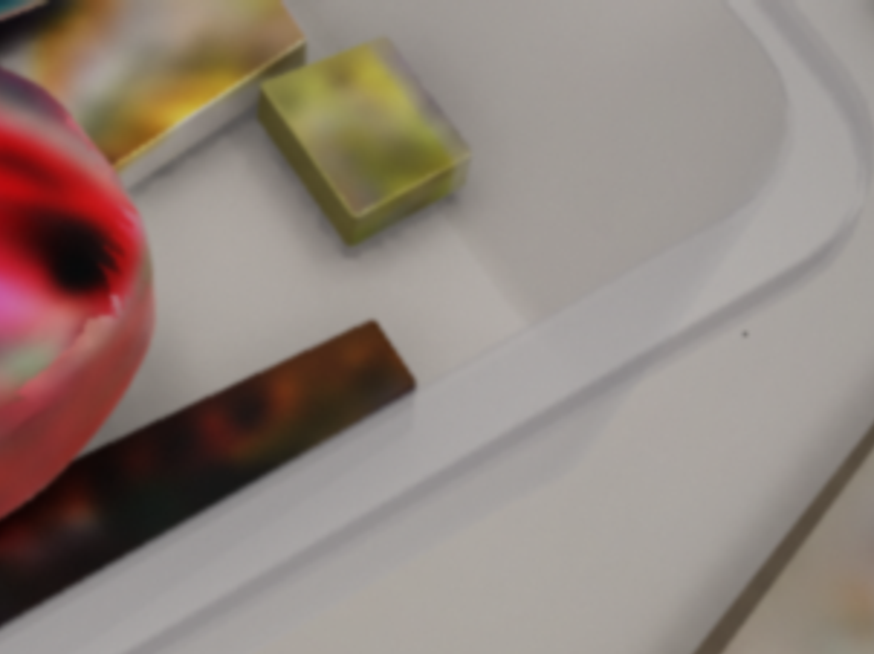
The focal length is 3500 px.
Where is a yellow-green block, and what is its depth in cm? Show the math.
Location: (374, 169)
Edge pixels: (302, 67), (408, 216)
Size in pixels = √((408 − 302)² + (216 − 67)²) = 183 px
Actual size ≈ 3.2 cm
Depth = focal length × actual size / size in pixels = 3500 × 3.2 / 183 = 61.2 cm
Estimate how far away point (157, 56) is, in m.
0.61
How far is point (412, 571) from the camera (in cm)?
58.3
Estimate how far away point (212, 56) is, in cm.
61.1
